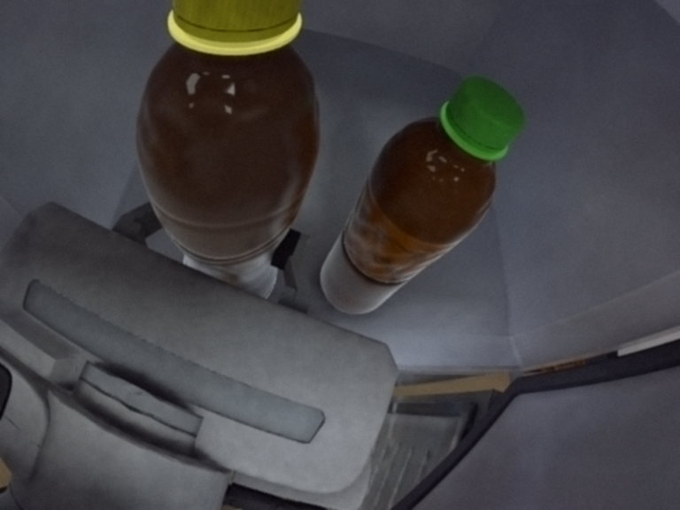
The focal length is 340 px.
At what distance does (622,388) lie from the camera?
0.563ft

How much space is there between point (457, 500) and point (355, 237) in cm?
21.0

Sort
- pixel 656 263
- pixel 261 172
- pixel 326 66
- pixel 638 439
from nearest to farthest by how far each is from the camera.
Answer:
1. pixel 261 172
2. pixel 638 439
3. pixel 656 263
4. pixel 326 66

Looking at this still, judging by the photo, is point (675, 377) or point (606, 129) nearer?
point (675, 377)

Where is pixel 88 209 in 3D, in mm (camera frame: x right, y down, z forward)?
(-203, -37, 225)

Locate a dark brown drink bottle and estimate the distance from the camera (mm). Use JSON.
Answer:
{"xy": [258, 134], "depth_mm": 79}

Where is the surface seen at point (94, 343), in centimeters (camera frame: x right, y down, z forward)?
(-10.0, 3.6, 11.2)

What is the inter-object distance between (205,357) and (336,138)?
0.306 metres

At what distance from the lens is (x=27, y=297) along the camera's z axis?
0.350 feet

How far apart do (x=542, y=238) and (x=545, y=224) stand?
0.048ft

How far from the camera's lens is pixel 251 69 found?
0.071 meters

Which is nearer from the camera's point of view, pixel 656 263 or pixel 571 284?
pixel 656 263

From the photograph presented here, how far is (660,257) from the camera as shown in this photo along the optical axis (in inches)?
6.60

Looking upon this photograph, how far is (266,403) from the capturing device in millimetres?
126

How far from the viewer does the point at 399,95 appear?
0.434 m

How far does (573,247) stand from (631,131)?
0.382ft

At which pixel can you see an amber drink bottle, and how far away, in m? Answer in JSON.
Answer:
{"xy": [418, 204], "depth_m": 0.142}

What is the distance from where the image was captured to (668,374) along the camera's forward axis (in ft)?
0.458

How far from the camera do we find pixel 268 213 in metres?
0.105
